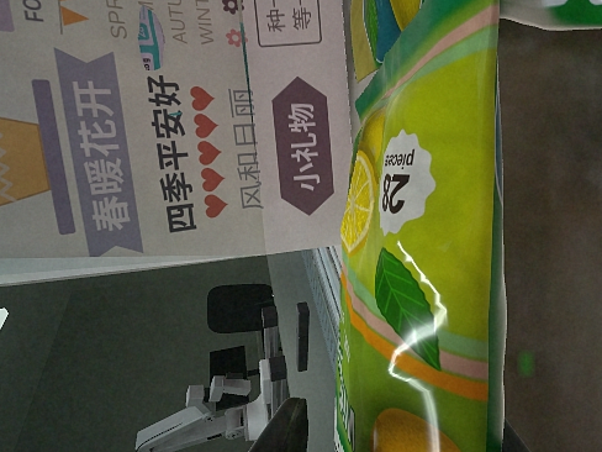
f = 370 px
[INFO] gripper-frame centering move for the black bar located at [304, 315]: 7.5 cm left; 19.4 cm down
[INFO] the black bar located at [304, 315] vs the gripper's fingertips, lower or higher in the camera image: higher
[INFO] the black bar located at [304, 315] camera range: 41.1 cm
